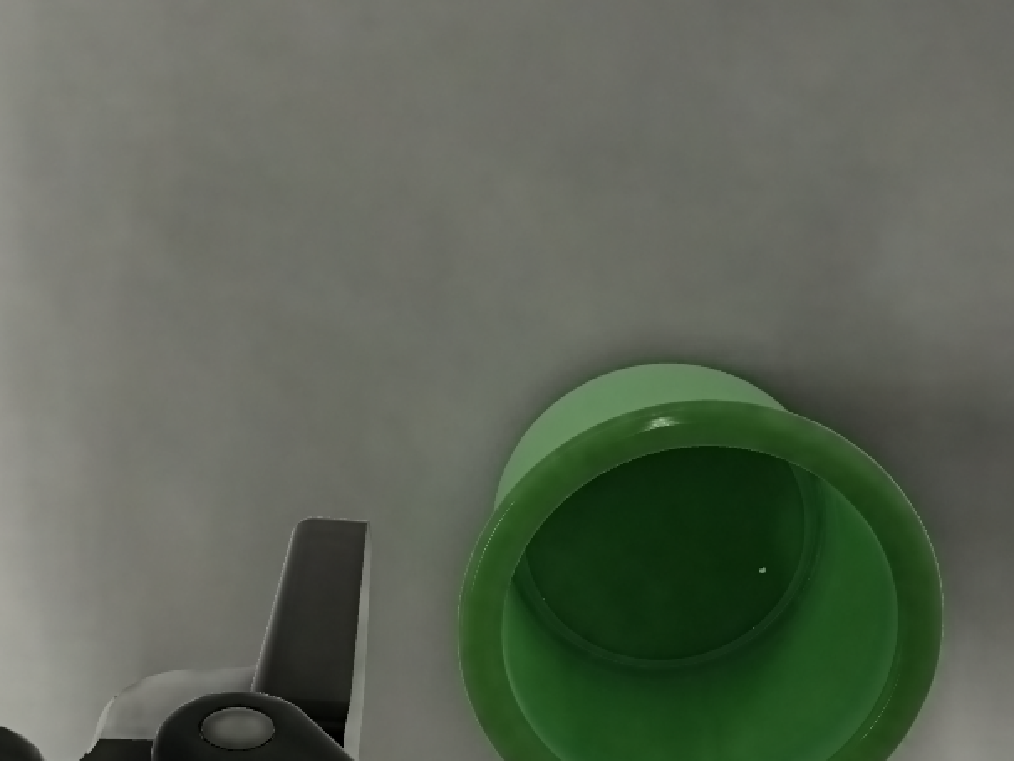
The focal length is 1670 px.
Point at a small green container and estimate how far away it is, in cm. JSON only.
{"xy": [651, 683], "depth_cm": 22.3}
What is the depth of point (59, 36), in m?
0.207
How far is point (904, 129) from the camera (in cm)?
20.9
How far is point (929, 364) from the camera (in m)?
0.218
